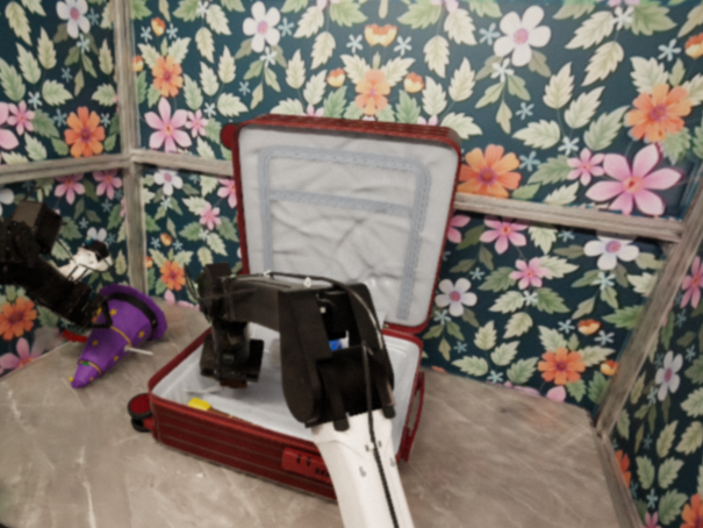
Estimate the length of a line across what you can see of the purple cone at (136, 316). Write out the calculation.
Physical size ≈ 13.7 cm
Endpoints: (123, 285), (146, 340)
Apparent size = sqrt((146 - 123)^2 + (340 - 285)^2) = 60 px
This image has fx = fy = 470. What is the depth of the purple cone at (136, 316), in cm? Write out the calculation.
Distance = focal length * physical size / apparent size = 470 * 13.7 / 60 = 107.3 cm
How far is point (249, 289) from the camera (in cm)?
56.9
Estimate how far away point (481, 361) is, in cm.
106.5
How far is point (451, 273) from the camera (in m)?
1.027
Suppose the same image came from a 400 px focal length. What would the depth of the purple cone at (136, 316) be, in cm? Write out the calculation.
Distance = focal length * physical size / apparent size = 400 * 13.7 / 60 = 91.3 cm
